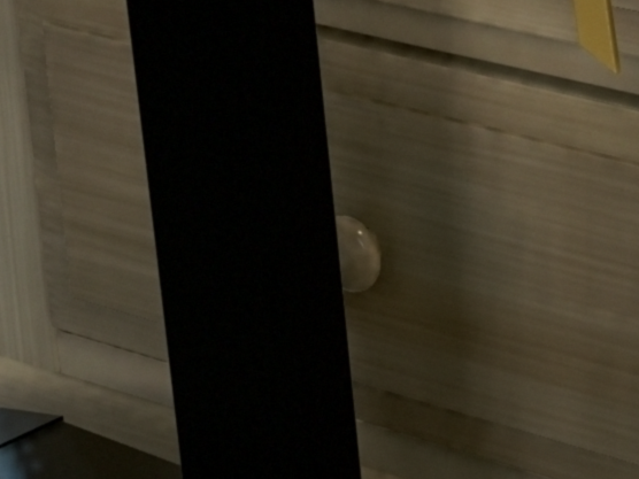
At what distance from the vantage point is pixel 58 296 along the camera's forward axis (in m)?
2.562

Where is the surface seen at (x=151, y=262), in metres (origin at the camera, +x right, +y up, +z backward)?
(-0.094, -0.013, -2.488)

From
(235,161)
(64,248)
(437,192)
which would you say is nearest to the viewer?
(235,161)

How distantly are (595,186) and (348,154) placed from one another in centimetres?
17.1

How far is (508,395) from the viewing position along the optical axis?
232.4cm

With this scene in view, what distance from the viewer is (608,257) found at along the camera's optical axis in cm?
224.2

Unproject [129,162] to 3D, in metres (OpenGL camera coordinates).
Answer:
(-0.106, 0.043, -2.473)

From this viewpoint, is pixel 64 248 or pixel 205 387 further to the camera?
pixel 64 248

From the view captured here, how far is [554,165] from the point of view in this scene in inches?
88.46

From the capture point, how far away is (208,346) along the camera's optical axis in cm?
221.9

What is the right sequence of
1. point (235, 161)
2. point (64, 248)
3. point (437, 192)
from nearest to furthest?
point (235, 161), point (437, 192), point (64, 248)

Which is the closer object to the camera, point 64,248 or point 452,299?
point 452,299

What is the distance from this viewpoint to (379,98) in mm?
2322

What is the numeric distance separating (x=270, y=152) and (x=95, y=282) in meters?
0.414

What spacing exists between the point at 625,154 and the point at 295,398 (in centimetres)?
20.5

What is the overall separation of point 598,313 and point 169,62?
264 mm

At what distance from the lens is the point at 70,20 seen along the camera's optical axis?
2473 millimetres

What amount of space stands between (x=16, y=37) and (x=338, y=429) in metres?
0.425

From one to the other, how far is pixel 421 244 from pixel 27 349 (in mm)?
362

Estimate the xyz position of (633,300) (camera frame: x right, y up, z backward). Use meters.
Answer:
(0.158, -0.031, -2.239)

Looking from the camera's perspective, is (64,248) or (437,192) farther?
(64,248)

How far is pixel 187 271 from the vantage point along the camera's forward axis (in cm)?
221.1

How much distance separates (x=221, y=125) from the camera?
7.062 ft
